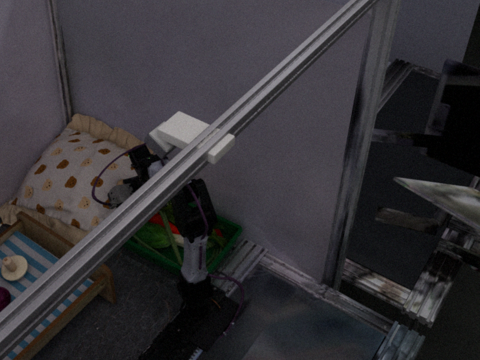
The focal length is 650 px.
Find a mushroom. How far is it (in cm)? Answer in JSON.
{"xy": [16, 267], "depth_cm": 186.6}
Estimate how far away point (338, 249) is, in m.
1.903
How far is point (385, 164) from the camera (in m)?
2.364
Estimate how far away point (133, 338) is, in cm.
182.4
